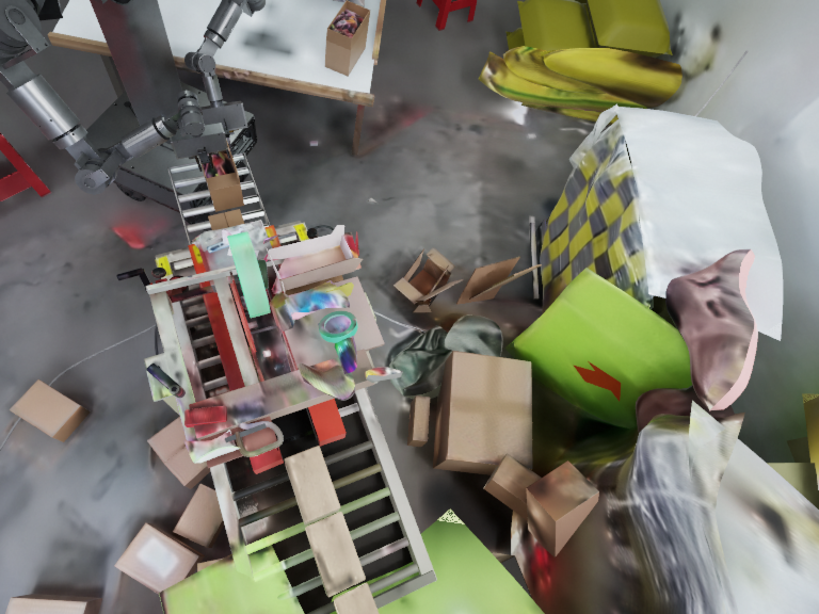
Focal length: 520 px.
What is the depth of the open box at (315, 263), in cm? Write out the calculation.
True size: about 12.7 cm
Edge pixels: (307, 239), (322, 280)
Size in the image = sqrt((322 - 307)^2 + (280 - 239)^2) = 44 px
Depth = focal length * true size / size in the image = 520 * 12.7 / 44 = 150.1 cm
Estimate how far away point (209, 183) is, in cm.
182.0
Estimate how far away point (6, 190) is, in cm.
230.0
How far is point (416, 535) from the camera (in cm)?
158.5
